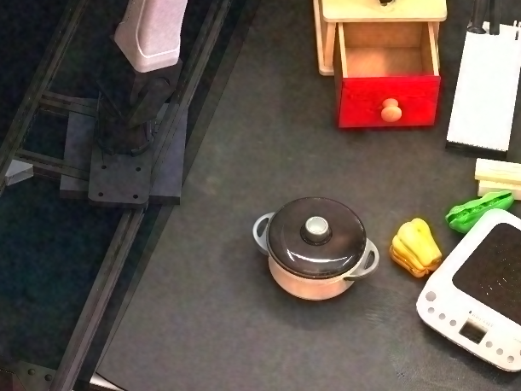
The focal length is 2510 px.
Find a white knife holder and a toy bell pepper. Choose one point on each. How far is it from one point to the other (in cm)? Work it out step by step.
White knife holder: at (487, 89), depth ~ 297.0 cm
Toy bell pepper: at (413, 237), depth ~ 286.4 cm
Offset in the image plane ~ 19.1 cm
Depth offset = 297.0 - 286.4 = 10.6 cm
Total distance = sqrt(offset in the image plane**2 + depth offset**2) = sqrt(19.1**2 + 10.6**2) = 21.8 cm
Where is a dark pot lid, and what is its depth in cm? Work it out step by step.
Pixel: (332, 242)
Opposite edges: (266, 238), (366, 238)
Span in the image = 366 - 266 = 100 px
Real span ~ 11.4 cm
Distance = focal length * real span / span in the image = 2510 * 11.4 / 100 = 286.1 cm
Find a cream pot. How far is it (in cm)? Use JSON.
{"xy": [308, 292], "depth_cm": 283.1}
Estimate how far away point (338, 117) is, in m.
3.00
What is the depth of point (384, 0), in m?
2.98
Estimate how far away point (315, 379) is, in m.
2.79
